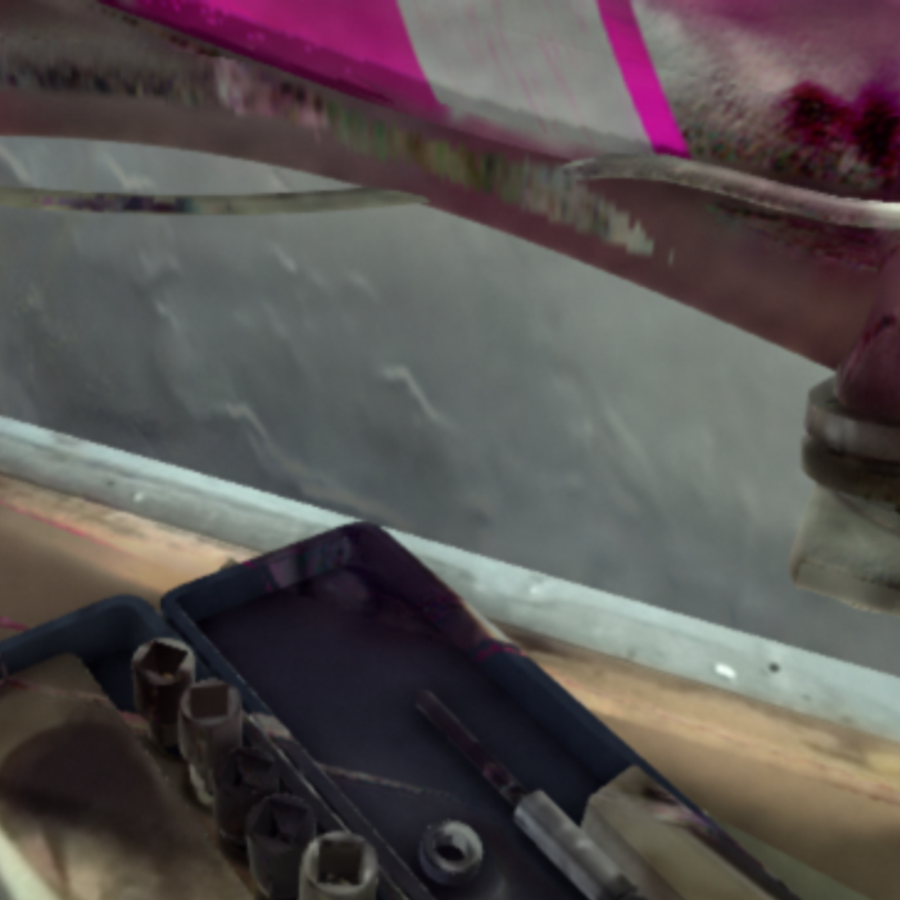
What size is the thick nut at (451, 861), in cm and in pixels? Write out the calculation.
True span ≈ 2.0 cm
Endpoints: (451, 820), (451, 884)
Span in the image = 884 - 820 = 64 px
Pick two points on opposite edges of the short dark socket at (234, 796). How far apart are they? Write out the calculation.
True span ≈ 1.7 cm
Endpoints: (212, 796), (266, 796)
Span in the image = 266 - 212 = 54 px
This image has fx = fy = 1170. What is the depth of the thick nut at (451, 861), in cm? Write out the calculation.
Distance from the camera = focal length * true span / span in the image = 1170 * 2.0 / 64 = 36.6 cm
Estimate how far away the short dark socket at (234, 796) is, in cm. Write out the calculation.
Distance from the camera = focal length * true span / span in the image = 1170 * 1.7 / 54 = 36.8 cm
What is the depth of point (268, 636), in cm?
44.7
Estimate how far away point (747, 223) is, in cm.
22.9
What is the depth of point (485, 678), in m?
0.44
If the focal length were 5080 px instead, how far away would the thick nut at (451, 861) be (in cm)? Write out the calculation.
Distance from the camera = focal length * true span / span in the image = 5080 * 2.0 / 64 = 158.8 cm
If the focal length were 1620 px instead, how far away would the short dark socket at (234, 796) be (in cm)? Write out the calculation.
Distance from the camera = focal length * true span / span in the image = 1620 * 1.7 / 54 = 51.0 cm
